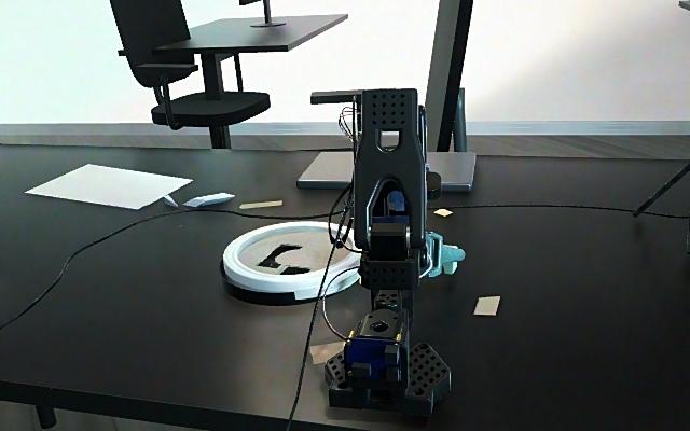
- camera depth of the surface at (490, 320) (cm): 73.6
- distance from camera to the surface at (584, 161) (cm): 121.9
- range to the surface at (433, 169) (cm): 117.0
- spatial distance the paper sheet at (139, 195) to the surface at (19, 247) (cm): 22.8
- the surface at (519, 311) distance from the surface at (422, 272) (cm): 11.5
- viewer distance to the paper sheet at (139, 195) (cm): 117.7
